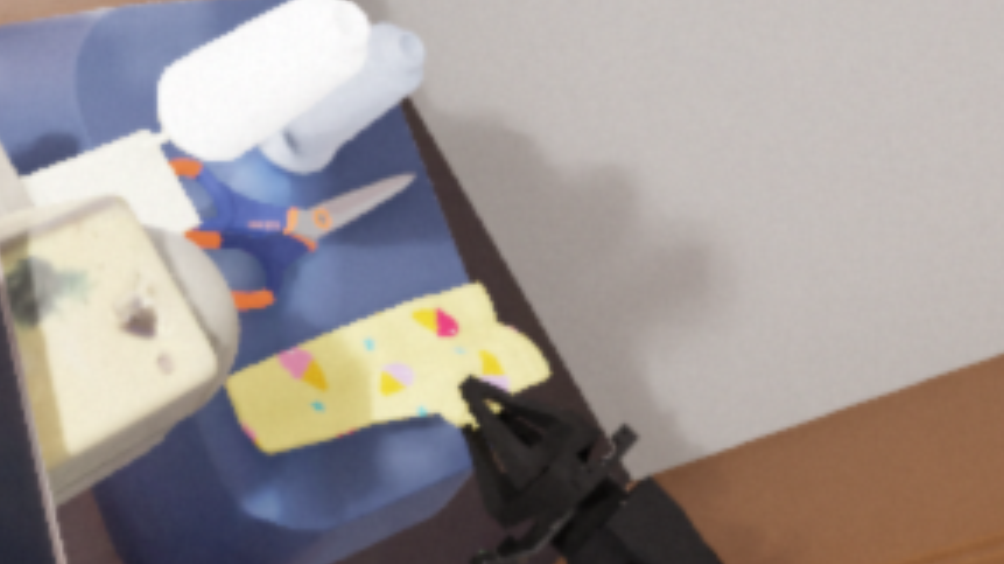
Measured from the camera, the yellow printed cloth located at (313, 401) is 998 mm away.
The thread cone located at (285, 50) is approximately 45 mm in width.
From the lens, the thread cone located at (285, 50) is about 735 mm away.
